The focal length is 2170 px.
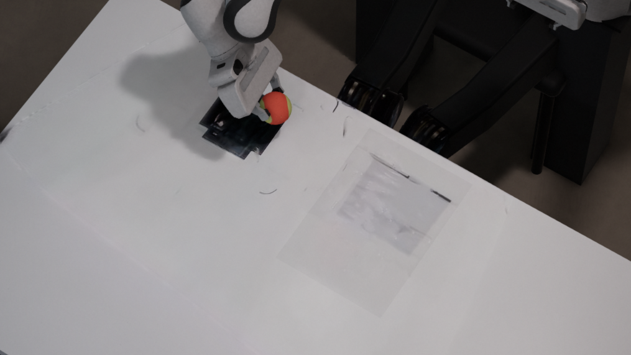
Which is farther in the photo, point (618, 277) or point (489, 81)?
point (489, 81)

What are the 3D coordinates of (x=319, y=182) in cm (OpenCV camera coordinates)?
(0.8, 1.0, 436.6)

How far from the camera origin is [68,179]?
14.353ft

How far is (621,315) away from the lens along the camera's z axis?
166.14 inches

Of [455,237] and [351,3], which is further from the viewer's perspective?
[351,3]

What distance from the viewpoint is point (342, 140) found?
14.471 ft

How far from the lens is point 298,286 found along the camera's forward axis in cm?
425.7

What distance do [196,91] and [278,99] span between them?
21.9 cm

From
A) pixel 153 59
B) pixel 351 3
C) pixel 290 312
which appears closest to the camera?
pixel 290 312

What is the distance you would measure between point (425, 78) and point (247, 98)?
116.3 centimetres

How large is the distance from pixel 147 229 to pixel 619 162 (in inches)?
55.86

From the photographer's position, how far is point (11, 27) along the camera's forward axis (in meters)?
5.442

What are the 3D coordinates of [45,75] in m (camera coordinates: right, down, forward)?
(-0.670, -0.253, 5.374)

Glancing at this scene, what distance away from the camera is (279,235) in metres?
4.311

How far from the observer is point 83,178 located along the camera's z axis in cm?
437.6

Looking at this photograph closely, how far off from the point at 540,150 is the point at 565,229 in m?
0.828

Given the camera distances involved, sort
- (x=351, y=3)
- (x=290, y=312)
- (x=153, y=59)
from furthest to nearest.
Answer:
(x=351, y=3), (x=153, y=59), (x=290, y=312)

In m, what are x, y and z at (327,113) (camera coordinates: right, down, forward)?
(0.025, -0.131, 4.441)

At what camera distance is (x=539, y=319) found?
166.04 inches

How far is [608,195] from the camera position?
5199mm

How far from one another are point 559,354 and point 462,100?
0.738 m

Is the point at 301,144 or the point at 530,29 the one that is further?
the point at 530,29

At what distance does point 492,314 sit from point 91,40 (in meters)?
1.031
